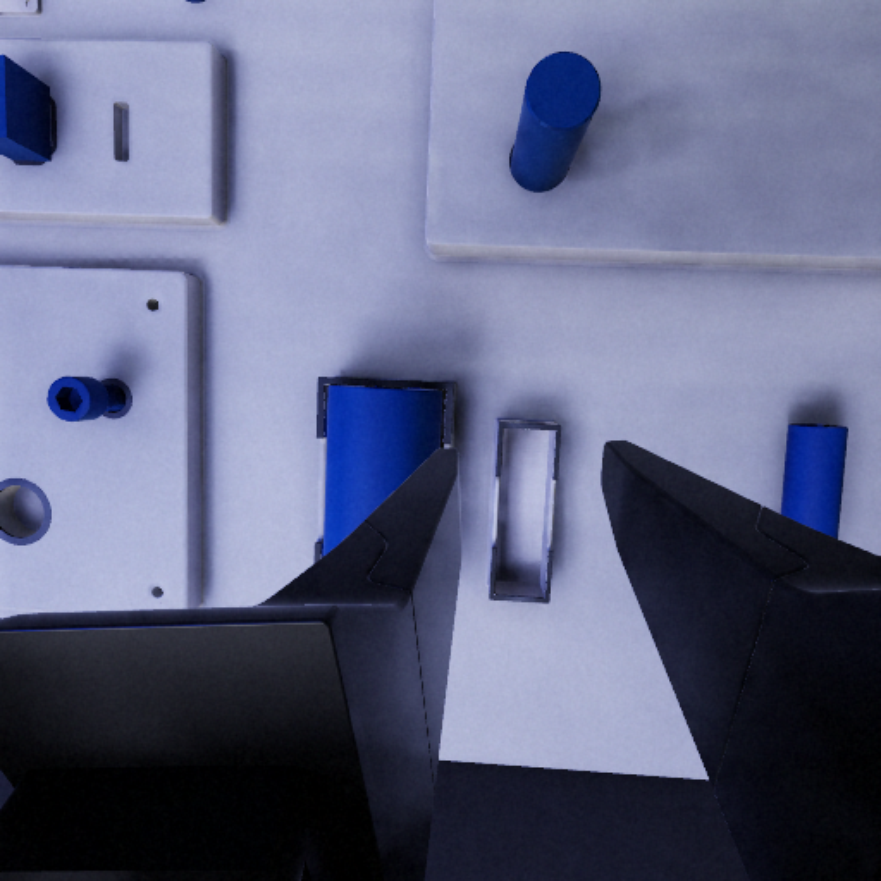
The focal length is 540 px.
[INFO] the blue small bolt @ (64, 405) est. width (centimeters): 1.2
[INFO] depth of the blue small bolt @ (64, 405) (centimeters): 15.3
